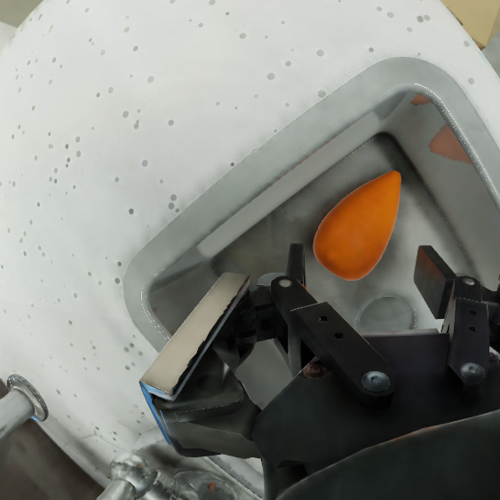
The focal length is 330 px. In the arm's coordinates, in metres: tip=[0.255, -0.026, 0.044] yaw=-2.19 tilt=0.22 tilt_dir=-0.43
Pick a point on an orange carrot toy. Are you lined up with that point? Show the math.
Orange carrot toy: at (375, 206)
Going straight down, the gripper lands at: (353, 242)
Offset right in the picture: about 0.009 m
Offset up in the picture: about 0.026 m
Picture right, in the arm's axes = (cos(yaw), sin(yaw)) = (cos(-2.19), sin(-2.19)) = (-0.580, -0.814)
Picture up, in the arm's axes = (-sin(yaw), cos(yaw)) = (0.814, -0.580)
Move = offset right * picture right + offset up * picture up = 0.009 * (-0.580, -0.814) + 0.026 * (0.814, -0.580) = (0.016, -0.022) m
Target = tip + move = (0.255, -0.026) + (0.016, -0.022) = (0.271, -0.048) m
Distance to move = sqrt(0.016^2 + (-0.022)^2) = 0.027 m
Lined up (within 0.02 m)? 0.027 >= 0.02, so no
